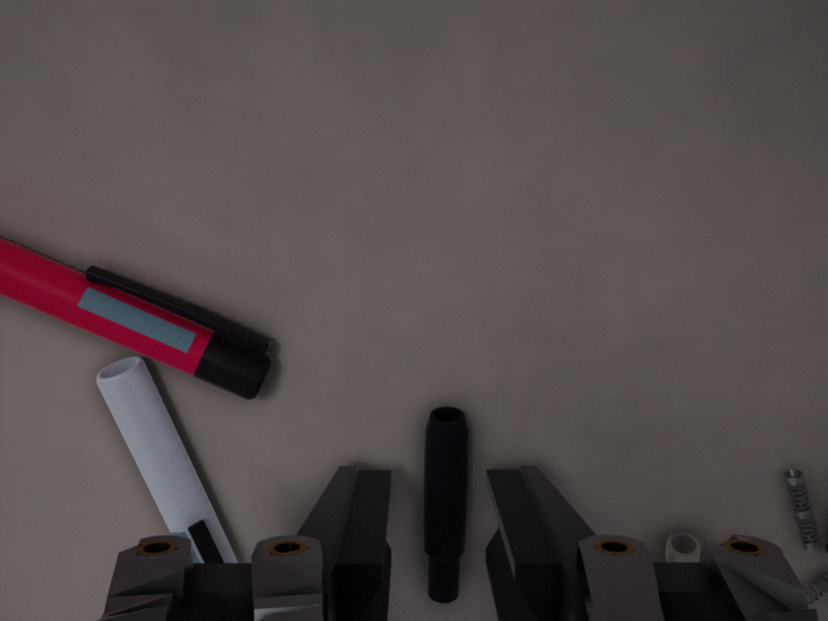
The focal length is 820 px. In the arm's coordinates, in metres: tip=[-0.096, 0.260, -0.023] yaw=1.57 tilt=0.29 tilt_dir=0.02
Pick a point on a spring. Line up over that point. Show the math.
Spring: pixel (797, 482)
Going straight down, the gripper lands at: (438, 504)
Gap right in the image: about 0.086 m
Gap up in the image: about 0.001 m
Image right, in the arm's axes = (cos(yaw), sin(yaw)) = (cos(1.57), sin(1.57)) = (0.001, 1.000)
Image up, in the arm's axes = (-sin(yaw), cos(yaw)) = (-1.000, 0.001)
Move = gap right * image right + gap up * image up = 0.086 * (0.001, 1.000) + 0.001 * (-1.000, 0.001) = (-0.001, 0.086) m
Goal = tip + move = (-0.096, 0.260) + (-0.001, 0.086) = (-0.097, 0.346) m
Distance to move = sqrt((-0.001)^2 + 0.086^2) = 0.086 m
Already lined up (within 0.02 m)? 0.086 >= 0.02, so no
